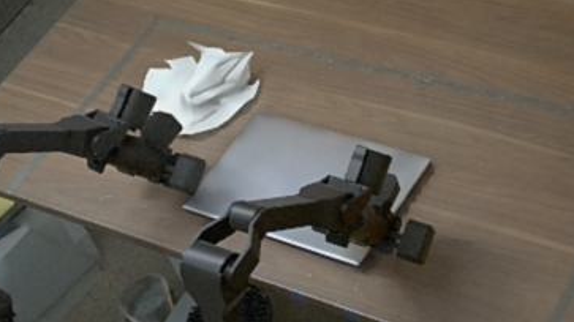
Q: I'd like the distance from the camera to the clear container at column 146, row 294. Answer in m.
A: 3.54
Q: Please estimate how far the white cloth at column 207, row 104 lies from the clear container at column 146, row 294. Answer in m.
A: 1.06
Q: The white cloth at column 207, row 104 and the surface at column 45, row 288: how much farther off is the second one in m?
A: 1.00
Q: Give an estimate of the distance between the surface at column 277, row 174 and the surface at column 252, row 54. Answer in m.
A: 0.29
Q: What's the depth of the surface at column 87, row 153 in this frame in m?
A: 2.28
Q: The surface at column 237, row 73 to the surface at column 358, row 56, how far in m?
A: 0.22
